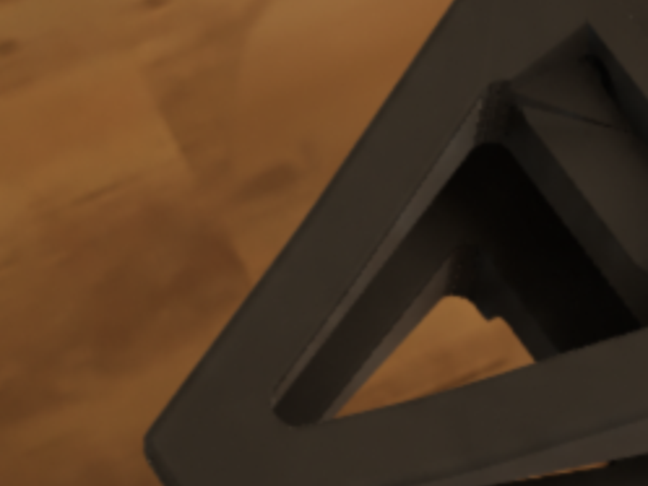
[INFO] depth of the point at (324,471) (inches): 15
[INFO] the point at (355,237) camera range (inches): 15
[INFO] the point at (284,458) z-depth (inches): 15
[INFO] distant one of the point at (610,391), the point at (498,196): point at (498,196)
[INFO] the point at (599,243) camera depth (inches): 15
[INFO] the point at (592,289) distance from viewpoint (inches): 17
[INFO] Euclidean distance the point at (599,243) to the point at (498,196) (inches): 2
